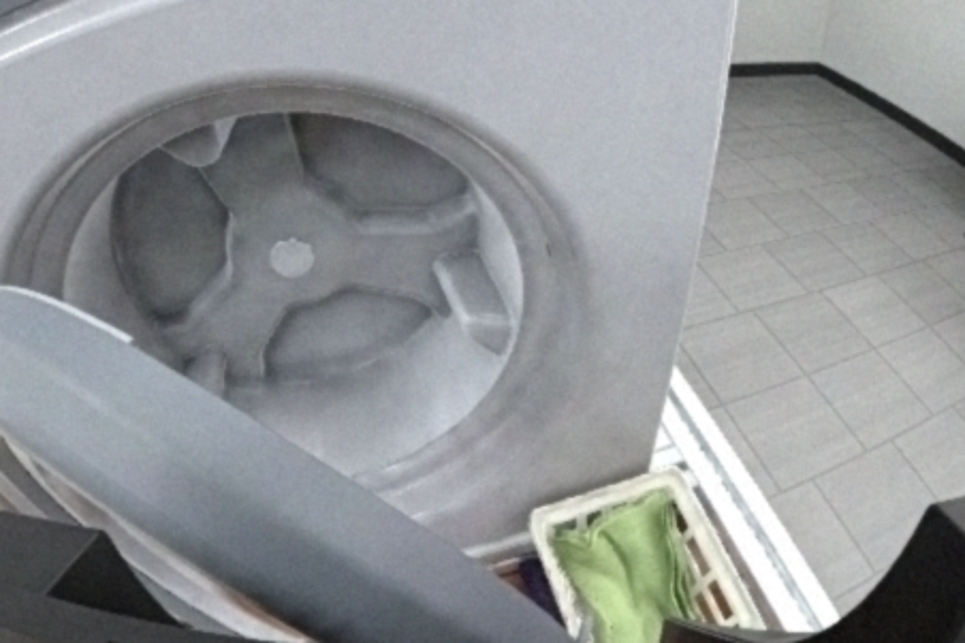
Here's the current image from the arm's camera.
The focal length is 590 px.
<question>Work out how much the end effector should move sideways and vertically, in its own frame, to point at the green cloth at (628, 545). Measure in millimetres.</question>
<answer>right by 69 mm, down by 123 mm</answer>
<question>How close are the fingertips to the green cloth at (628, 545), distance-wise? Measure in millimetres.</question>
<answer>225 mm</answer>
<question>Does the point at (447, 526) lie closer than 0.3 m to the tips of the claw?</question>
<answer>yes</answer>
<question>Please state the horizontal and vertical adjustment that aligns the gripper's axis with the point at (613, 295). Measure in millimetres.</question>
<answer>right by 42 mm, up by 54 mm</answer>
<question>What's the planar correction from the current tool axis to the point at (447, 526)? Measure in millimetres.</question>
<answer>left by 42 mm, down by 97 mm</answer>
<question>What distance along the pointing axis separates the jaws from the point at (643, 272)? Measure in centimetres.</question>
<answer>13.1 cm</answer>
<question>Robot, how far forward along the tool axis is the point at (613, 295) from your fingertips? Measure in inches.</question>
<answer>5.2 in</answer>
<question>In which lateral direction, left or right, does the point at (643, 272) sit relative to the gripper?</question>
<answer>right</answer>
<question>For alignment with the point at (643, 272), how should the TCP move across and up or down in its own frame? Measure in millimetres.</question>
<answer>right by 54 mm, up by 64 mm</answer>
